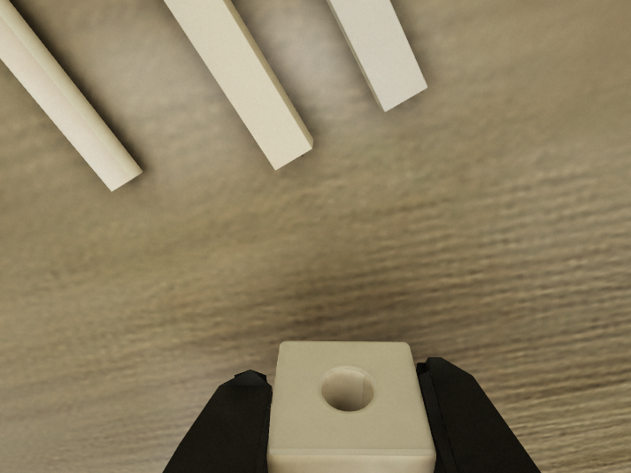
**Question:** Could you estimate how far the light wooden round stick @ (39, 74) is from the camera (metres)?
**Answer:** That's 0.081 m.

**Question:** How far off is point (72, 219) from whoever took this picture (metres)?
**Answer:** 0.104 m from the camera.

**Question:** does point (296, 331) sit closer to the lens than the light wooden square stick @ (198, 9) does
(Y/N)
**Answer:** N

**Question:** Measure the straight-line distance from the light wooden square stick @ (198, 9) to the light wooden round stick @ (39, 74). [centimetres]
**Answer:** Looks like 3.7 cm.

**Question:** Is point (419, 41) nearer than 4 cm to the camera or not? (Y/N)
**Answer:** N

